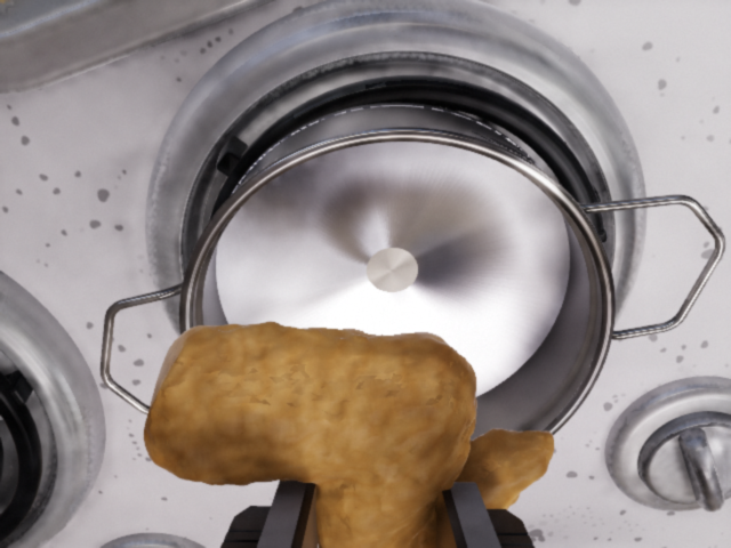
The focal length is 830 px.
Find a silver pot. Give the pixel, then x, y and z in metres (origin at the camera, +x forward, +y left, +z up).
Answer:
(460, 199), at (0.199, -0.023, 0.018)

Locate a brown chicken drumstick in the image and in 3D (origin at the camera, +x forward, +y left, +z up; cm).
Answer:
[303,424], at (13.3, 1.0, -2.4)

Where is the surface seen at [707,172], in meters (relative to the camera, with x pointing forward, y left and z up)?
(0.222, -0.092, 0.027)

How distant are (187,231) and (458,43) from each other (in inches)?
3.30

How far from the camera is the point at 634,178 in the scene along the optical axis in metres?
0.211

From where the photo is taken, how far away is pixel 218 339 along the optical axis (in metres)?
0.136

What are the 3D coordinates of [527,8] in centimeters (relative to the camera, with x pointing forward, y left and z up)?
(20.0, -3.9, 6.4)

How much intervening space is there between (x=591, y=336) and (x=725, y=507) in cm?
13.4

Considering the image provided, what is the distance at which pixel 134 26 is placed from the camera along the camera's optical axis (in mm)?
197

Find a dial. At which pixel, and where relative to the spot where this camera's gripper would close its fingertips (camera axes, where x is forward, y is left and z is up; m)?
(674, 474), offset (0.113, -0.095, -0.014)

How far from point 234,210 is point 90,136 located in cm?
6.6

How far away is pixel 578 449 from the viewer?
0.270 meters

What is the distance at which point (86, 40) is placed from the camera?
19.8 centimetres

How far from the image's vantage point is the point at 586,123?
0.201 meters

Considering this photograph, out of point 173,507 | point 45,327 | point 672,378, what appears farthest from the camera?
point 173,507

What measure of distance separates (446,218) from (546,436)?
0.065 metres

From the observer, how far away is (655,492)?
265mm

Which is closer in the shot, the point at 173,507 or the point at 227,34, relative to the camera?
the point at 227,34

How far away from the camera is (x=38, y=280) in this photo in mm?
234

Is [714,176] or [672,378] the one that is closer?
[714,176]
